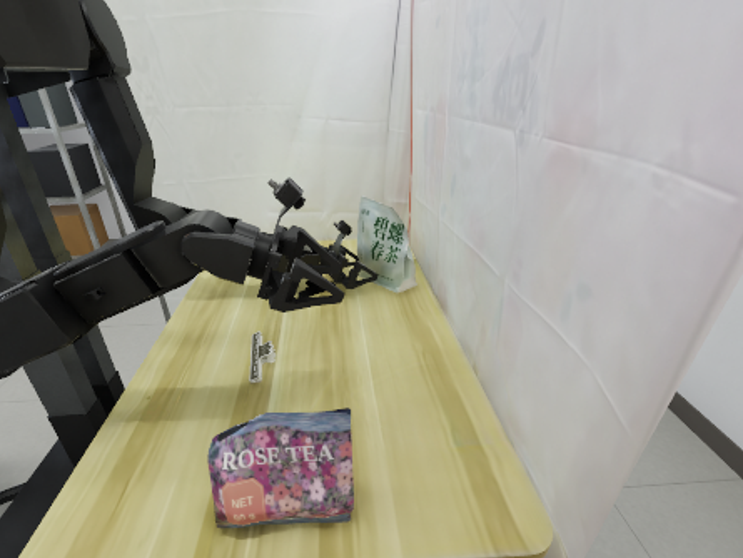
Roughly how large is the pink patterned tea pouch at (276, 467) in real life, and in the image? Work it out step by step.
Actual size ≈ 15.8 cm
Opposite edges: (208, 471), (352, 464)
Size in pixels = √((352 - 208)² + (471 - 464)²) = 144 px
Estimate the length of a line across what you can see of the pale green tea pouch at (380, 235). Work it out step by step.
Actual size ≈ 21.8 cm
Opposite edges: (373, 200), (392, 290)
Size in pixels = √((392 - 373)² + (290 - 200)²) = 92 px
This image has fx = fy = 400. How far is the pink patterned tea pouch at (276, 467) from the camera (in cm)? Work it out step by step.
Depth = focal length × actual size / size in pixels = 400 × 15.8 / 144 = 43.9 cm
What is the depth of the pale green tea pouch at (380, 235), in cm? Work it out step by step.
Depth = focal length × actual size / size in pixels = 400 × 21.8 / 92 = 94.8 cm
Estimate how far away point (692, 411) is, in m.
1.54
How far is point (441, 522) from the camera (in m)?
0.47
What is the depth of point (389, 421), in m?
0.61
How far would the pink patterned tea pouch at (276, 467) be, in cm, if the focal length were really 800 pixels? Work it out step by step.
Depth = focal length × actual size / size in pixels = 800 × 15.8 / 144 = 87.8 cm
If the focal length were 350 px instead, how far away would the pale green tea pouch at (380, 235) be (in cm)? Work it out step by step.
Depth = focal length × actual size / size in pixels = 350 × 21.8 / 92 = 82.9 cm
